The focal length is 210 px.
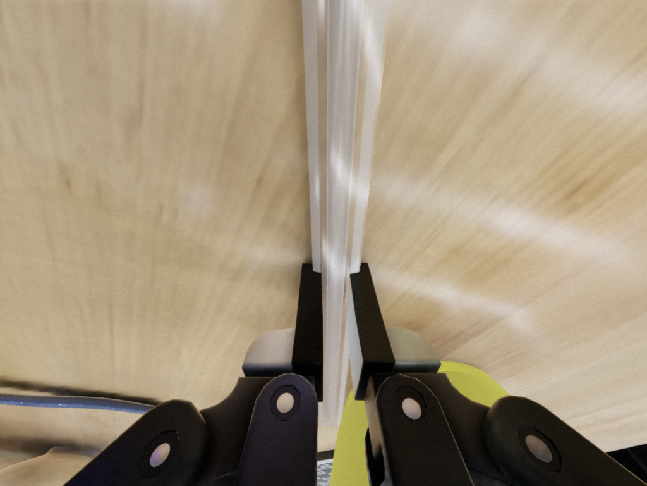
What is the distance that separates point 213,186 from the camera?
0.204ft

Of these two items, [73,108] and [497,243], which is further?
[497,243]

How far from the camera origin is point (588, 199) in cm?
6.4

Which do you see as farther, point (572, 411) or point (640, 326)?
point (572, 411)

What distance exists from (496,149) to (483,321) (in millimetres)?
79

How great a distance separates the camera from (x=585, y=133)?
0.054m

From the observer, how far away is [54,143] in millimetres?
56

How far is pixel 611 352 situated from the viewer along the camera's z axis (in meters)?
0.112

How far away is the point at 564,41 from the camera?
0.045m

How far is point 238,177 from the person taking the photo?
6.1 cm

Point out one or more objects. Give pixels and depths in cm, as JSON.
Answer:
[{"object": "blue plastic utensil", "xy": [67, 404], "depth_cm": 13.0}]

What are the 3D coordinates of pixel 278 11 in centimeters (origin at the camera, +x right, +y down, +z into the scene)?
(-0.9, -4.7, 4.2)

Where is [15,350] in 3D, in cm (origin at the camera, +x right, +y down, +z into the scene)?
(-16.3, 5.7, 11.1)

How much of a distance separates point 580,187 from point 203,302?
0.452 ft

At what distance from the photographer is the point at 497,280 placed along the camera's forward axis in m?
0.083

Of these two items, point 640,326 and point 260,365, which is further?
point 640,326

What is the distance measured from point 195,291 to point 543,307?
0.150m

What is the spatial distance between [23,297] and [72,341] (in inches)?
1.27
